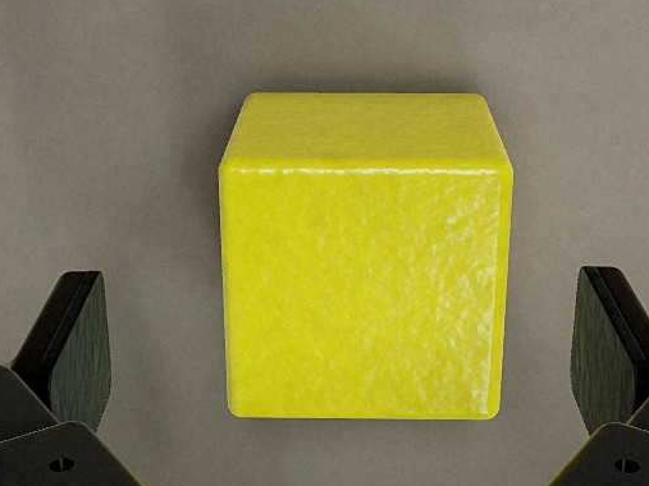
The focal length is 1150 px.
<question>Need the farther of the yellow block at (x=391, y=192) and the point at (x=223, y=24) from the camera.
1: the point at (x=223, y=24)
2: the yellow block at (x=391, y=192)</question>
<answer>1: the point at (x=223, y=24)</answer>
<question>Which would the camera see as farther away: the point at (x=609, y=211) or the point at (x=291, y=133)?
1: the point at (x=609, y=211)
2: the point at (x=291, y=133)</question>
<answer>1: the point at (x=609, y=211)</answer>
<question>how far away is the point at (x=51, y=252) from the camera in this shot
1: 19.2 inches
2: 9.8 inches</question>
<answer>2: 9.8 inches</answer>
